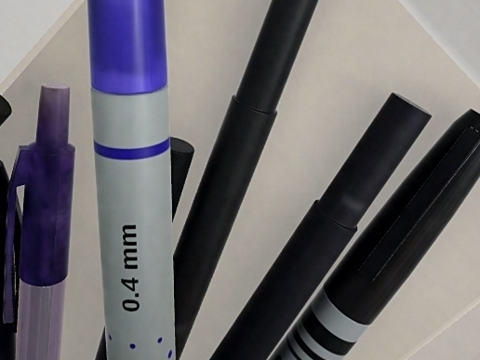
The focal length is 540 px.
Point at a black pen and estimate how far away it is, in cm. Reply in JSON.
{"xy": [218, 220], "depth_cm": 11.0}
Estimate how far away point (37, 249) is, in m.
0.11
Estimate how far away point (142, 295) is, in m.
0.08
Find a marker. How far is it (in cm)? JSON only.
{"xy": [143, 85], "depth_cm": 6.9}
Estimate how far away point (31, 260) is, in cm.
11.1
